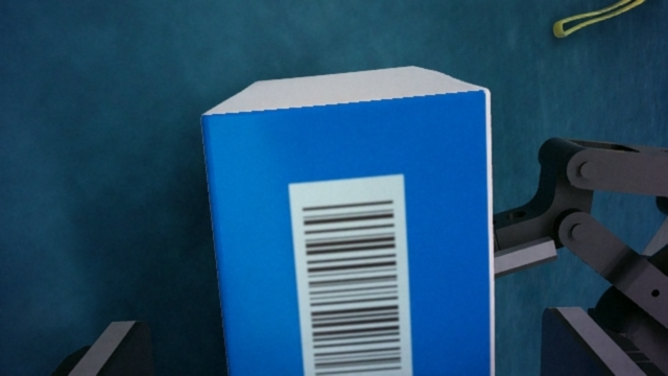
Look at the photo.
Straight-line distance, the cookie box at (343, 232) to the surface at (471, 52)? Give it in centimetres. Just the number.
20.8
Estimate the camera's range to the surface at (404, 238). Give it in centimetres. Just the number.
12.5
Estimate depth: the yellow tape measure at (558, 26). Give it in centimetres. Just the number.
36.7
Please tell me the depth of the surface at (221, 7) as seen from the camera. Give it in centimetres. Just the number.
20.1
